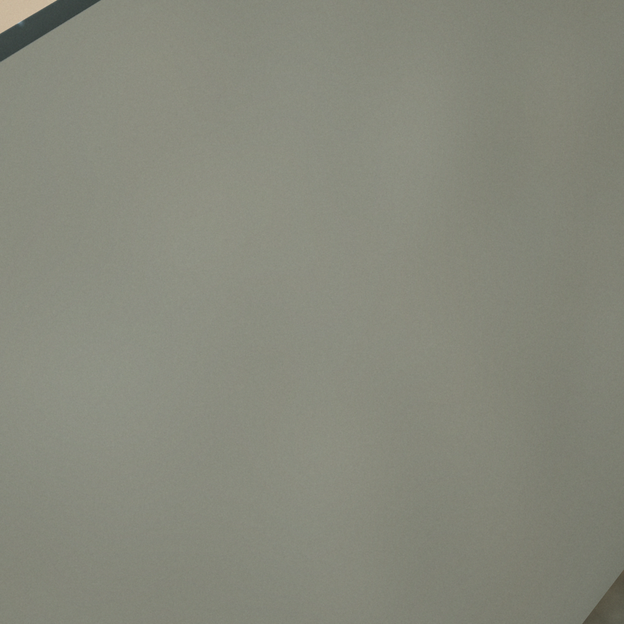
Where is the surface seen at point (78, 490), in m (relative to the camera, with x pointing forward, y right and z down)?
(0.672, -0.211, 0.161)

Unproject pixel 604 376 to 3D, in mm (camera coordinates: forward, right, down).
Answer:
(1087, 426, 94)

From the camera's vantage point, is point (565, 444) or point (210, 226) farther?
point (565, 444)

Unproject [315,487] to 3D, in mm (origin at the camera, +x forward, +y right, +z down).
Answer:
(826, 4, 195)

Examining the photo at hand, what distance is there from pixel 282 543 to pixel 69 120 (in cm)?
48.8

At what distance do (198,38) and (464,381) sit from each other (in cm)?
51.3

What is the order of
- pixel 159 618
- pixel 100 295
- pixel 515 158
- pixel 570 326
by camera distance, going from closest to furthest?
pixel 100 295 → pixel 159 618 → pixel 515 158 → pixel 570 326

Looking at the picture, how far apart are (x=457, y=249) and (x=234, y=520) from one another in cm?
39.6

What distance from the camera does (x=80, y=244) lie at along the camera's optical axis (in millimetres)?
630

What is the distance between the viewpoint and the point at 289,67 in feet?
2.32

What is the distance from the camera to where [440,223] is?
851 millimetres

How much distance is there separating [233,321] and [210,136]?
17.7cm

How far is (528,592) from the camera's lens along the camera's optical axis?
3.566ft

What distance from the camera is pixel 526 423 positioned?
1008 millimetres

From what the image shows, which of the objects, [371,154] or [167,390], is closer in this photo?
[167,390]

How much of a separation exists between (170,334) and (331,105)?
0.906 ft

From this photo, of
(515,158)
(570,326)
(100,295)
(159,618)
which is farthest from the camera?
(570,326)

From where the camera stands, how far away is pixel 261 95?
696mm

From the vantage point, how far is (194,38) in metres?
0.65

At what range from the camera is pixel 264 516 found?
794 mm

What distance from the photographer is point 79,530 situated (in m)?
0.68

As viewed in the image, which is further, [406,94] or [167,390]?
[406,94]

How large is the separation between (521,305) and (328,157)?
1.169 ft
